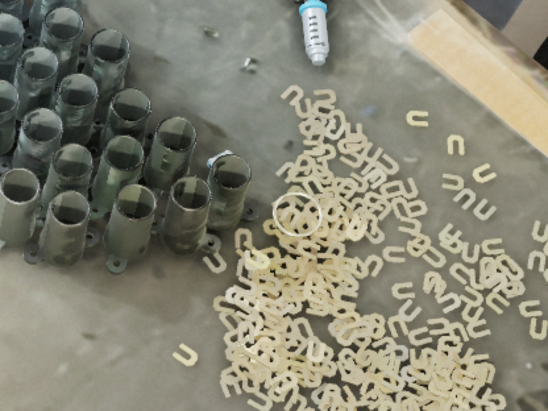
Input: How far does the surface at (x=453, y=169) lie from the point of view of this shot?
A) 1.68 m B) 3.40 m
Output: A
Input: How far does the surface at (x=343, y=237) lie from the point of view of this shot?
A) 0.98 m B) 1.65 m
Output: B
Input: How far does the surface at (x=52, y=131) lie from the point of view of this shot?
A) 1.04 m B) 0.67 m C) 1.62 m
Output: C
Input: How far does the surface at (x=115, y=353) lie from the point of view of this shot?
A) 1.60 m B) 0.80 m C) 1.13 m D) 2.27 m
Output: A
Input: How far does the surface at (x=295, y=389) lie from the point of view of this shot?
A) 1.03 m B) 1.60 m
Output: B
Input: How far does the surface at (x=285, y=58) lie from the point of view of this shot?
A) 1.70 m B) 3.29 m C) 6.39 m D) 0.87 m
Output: A
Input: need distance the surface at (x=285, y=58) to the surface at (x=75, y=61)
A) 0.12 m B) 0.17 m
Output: A
